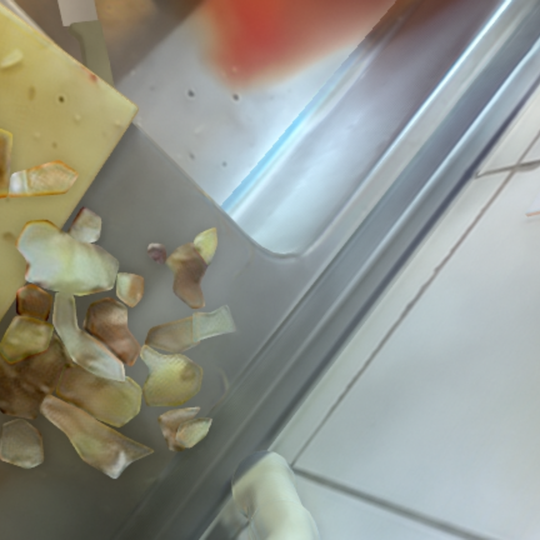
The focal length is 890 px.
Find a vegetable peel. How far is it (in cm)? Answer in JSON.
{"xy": [186, 280], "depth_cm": 76.4}
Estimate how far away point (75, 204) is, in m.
0.729
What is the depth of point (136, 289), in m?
0.744
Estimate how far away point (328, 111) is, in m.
1.109
